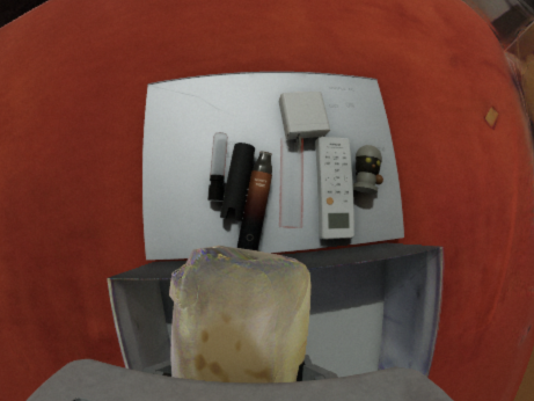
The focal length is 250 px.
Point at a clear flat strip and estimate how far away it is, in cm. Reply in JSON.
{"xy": [289, 146], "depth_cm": 28.0}
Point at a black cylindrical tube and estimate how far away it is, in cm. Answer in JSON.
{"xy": [235, 196], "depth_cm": 27.5}
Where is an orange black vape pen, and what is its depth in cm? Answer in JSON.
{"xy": [254, 196], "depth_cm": 28.3}
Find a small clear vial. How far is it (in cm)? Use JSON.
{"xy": [222, 137], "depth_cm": 28.5}
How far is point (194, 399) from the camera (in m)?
0.089
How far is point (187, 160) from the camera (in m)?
0.299
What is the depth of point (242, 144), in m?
0.278
